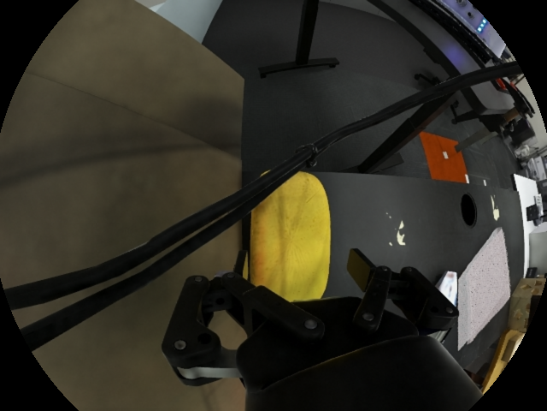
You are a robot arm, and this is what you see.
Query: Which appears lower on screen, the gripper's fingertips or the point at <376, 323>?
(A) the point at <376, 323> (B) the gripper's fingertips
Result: (A) the point at <376, 323>
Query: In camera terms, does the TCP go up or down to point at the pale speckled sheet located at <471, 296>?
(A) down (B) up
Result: (A) down
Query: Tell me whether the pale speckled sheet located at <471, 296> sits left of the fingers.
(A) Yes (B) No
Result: (B) No
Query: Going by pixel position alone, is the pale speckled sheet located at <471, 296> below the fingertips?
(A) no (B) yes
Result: (B) yes
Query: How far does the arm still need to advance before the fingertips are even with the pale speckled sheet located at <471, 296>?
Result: 0.006 meters
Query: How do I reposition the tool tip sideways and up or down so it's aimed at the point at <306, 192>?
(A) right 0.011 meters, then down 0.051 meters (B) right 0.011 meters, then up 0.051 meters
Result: (B) right 0.011 meters, then up 0.051 meters
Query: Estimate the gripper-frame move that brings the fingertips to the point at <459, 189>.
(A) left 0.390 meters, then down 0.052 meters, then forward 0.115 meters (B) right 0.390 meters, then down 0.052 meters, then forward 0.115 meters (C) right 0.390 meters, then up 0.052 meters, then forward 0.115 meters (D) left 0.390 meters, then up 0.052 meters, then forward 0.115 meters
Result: (C) right 0.390 meters, then up 0.052 meters, then forward 0.115 meters
